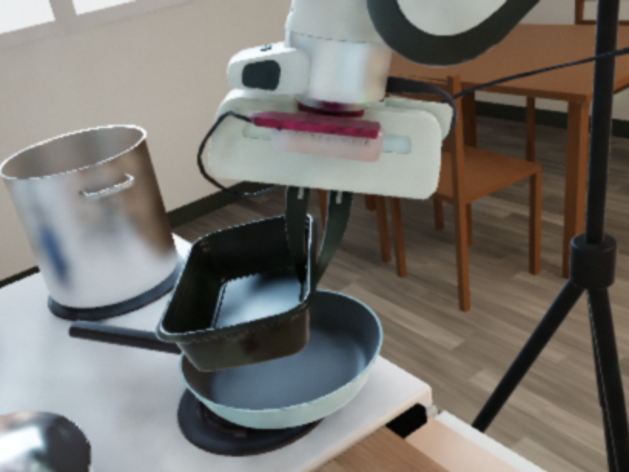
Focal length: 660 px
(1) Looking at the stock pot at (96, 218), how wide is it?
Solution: Approx. 21.6 centimeters
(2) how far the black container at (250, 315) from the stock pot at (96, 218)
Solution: Approx. 41.3 centimeters
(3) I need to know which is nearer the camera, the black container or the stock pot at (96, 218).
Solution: The black container
